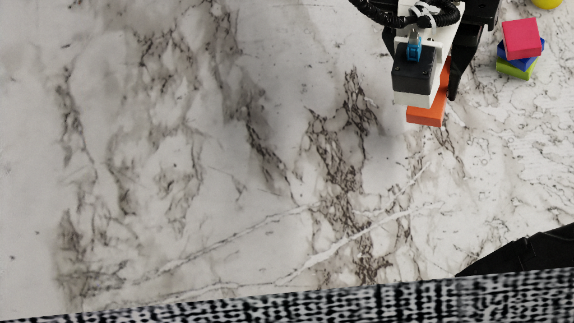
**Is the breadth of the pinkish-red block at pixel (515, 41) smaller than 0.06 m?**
yes

